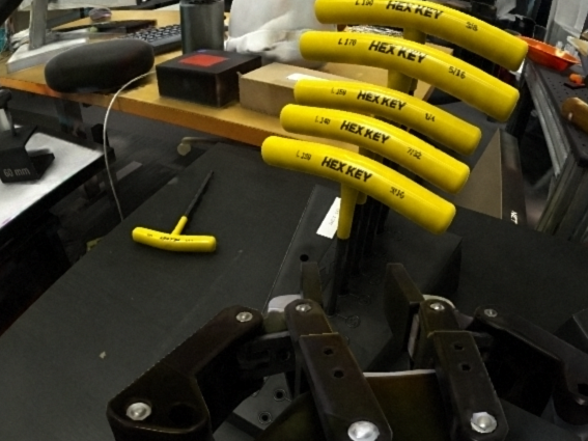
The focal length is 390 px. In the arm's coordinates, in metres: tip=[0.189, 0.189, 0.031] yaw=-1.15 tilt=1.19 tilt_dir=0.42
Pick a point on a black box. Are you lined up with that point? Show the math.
Black box: at (228, 87)
Going straight down, the gripper lands at: (327, 375)
Offset right in the picture ~ -0.115 m
Offset up in the picture ~ 0.400 m
Picture right, in the arm's axes = (cos(yaw), sin(yaw)) = (cos(-1.15), sin(-1.15)) = (0.408, -0.913)
Picture up, in the arm's axes = (-sin(yaw), cos(yaw)) = (0.913, 0.408)
Move = offset right * picture right + offset up * picture up = -0.115 * (0.408, -0.913) + 0.400 * (0.913, 0.408) = (0.318, 0.268) m
Target = tip + move = (0.189, 0.189) + (0.318, 0.268) = (0.507, 0.457) m
Distance to move = sqrt(0.318**2 + 0.268**2) = 0.416 m
Lined up (within 0.02 m)? 0.416 >= 0.02, so no
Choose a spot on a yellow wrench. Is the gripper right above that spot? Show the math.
Yellow wrench: at (356, 174)
Going straight down, the gripper lands at: (327, 375)
Offset right in the picture ~ 0.003 m
Offset up in the picture ~ 0.035 m
Picture right, in the arm's axes = (cos(yaw), sin(yaw)) = (cos(-1.15), sin(-1.15)) = (0.408, -0.913)
Picture up, in the arm's axes = (-sin(yaw), cos(yaw)) = (0.913, 0.408)
Move = offset right * picture right + offset up * picture up = 0.003 * (0.408, -0.913) + 0.035 * (0.913, 0.408) = (0.033, 0.012) m
Target = tip + move = (0.189, 0.189) + (0.033, 0.012) = (0.222, 0.201) m
Distance to move = sqrt(0.033**2 + 0.012**2) = 0.035 m
Lined up (within 0.02 m)? 0.035 >= 0.02, so no
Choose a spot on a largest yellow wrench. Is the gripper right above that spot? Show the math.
Largest yellow wrench: at (495, 39)
Going straight down, the gripper lands at: (327, 375)
Offset right in the picture ~ 0.077 m
Offset up in the picture ~ 0.079 m
Picture right, in the arm's axes = (cos(yaw), sin(yaw)) = (cos(-1.15), sin(-1.15)) = (0.408, -0.913)
Picture up, in the arm's axes = (-sin(yaw), cos(yaw)) = (0.913, 0.408)
Move = offset right * picture right + offset up * picture up = 0.077 * (0.408, -0.913) + 0.079 * (0.913, 0.408) = (0.104, -0.038) m
Target = tip + move = (0.189, 0.189) + (0.104, -0.038) = (0.293, 0.151) m
Distance to move = sqrt(0.104**2 + (-0.038)**2) = 0.111 m
Lined up (within 0.02 m)? 0.111 >= 0.02, so no
